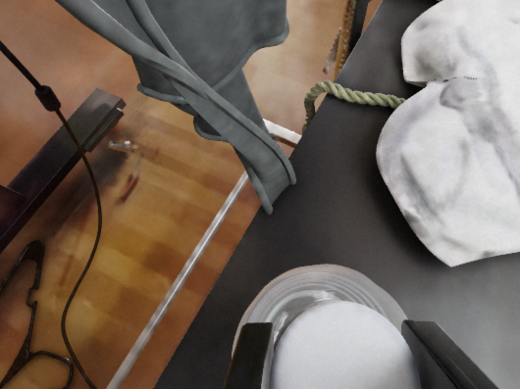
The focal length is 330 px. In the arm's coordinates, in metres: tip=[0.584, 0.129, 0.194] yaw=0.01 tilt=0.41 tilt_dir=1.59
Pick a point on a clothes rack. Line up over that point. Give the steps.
Clothes rack: at (352, 24)
Going straight down, the gripper lands at: (310, 338)
Error right in the image ≈ 0.055 m
Error up in the image ≈ 0.313 m
Image right, in the arm's axes = (cos(yaw), sin(yaw)) = (cos(0.01), sin(0.01)) = (1.000, 0.010)
Image up, in the arm's axes = (-sin(yaw), cos(yaw)) = (-0.010, 1.000)
Move = error right × image right + error up × image up = 0.055 × (1.000, 0.010) + 0.313 × (-0.010, 1.000) = (0.052, 0.314) m
Target = tip + move = (0.584, 0.129) + (0.052, 0.314) = (0.636, 0.443) m
Distance to move = √(0.052² + 0.314²) = 0.318 m
Lined up to begin with (within 0.02 m)? 0.318 ≥ 0.02, so no
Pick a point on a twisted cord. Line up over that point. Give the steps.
Twisted cord: at (323, 87)
Going straight down, the gripper lands at: (310, 338)
Error right in the image ≈ 0.018 m
Error up in the image ≈ 0.224 m
Image right, in the arm's axes = (cos(yaw), sin(yaw)) = (cos(0.01), sin(0.01)) = (1.000, 0.010)
Image up, in the arm's axes = (-sin(yaw), cos(yaw)) = (-0.010, 1.000)
Move = error right × image right + error up × image up = 0.018 × (1.000, 0.010) + 0.224 × (-0.010, 1.000) = (0.016, 0.224) m
Target = tip + move = (0.584, 0.129) + (0.016, 0.224) = (0.600, 0.353) m
Distance to move = √(0.016² + 0.224²) = 0.225 m
Lined up to begin with (within 0.02 m)? 0.225 ≥ 0.02, so no
